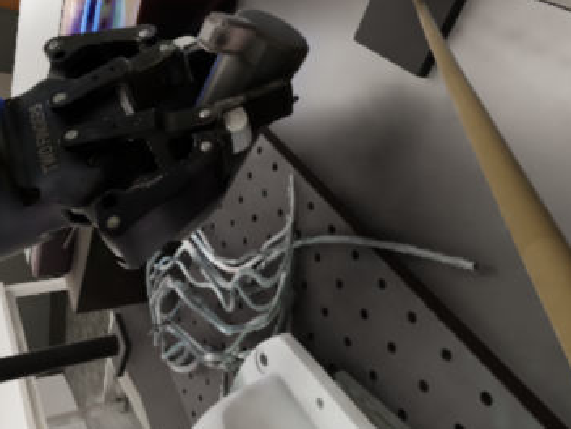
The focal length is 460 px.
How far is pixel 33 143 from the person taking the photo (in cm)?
19.6

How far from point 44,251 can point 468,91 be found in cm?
53.9

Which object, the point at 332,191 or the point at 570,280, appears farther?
the point at 332,191

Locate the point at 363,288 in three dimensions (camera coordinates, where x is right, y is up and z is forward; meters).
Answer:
(0.048, -0.044, 0.297)

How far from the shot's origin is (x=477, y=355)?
0.799 feet

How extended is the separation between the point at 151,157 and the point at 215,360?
0.216 metres

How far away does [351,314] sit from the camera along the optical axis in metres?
0.306

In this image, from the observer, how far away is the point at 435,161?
0.867 feet

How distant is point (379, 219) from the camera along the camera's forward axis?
11.83 inches

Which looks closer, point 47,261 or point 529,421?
point 529,421

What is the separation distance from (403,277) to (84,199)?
0.180 metres

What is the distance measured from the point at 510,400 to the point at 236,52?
8.07 inches

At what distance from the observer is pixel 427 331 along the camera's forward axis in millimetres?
263

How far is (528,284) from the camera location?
23.2 cm

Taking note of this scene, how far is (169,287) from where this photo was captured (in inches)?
18.33

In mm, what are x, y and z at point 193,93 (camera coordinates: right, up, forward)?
(-93, 124, 447)

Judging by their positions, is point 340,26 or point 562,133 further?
point 340,26
